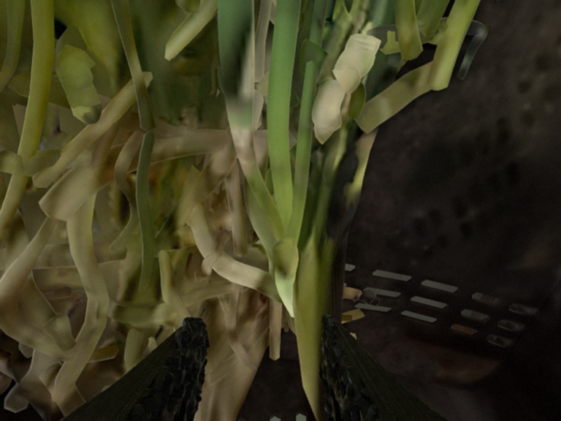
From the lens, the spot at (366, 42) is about 0.124 meters away.
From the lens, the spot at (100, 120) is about 0.119 meters away.
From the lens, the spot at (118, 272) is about 0.155 meters away.
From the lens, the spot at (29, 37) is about 0.105 meters away.
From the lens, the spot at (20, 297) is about 0.123 meters away.
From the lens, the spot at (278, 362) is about 0.245 meters away.
